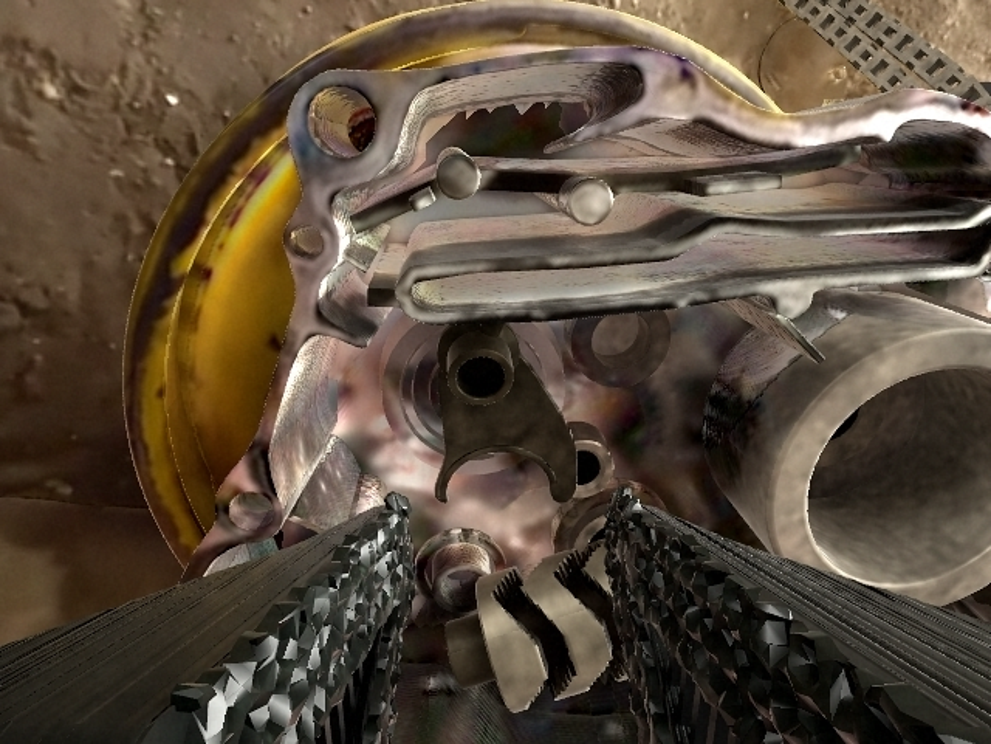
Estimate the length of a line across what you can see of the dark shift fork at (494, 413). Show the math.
True size ≈ 3.1 cm
Endpoints: (441, 413), (562, 413)
Size in pixels = 562 - 441 = 121 px
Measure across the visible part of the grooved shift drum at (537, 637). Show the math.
True size ≈ 3.6 cm
Endpoints: (517, 568), (557, 700)
Size in pixels = √((557 - 517)² + (700 - 568)²) = 138 px
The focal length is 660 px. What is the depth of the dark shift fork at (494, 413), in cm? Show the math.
Distance from the camera = focal length × true size / size in pixels = 660 × 3.1 / 121 = 16.9 cm
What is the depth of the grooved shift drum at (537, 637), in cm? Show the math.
Distance from the camera = focal length × true size / size in pixels = 660 × 3.6 / 138 = 17.2 cm
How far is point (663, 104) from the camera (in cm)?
11.2
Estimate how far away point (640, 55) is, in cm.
10.9
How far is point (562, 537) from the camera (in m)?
0.202
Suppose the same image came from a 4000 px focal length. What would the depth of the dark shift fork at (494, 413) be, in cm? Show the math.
Distance from the camera = focal length × true size / size in pixels = 4000 × 3.1 / 121 = 102.5 cm
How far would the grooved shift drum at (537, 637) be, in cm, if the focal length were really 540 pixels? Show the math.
Distance from the camera = focal length × true size / size in pixels = 540 × 3.6 / 138 = 14.1 cm
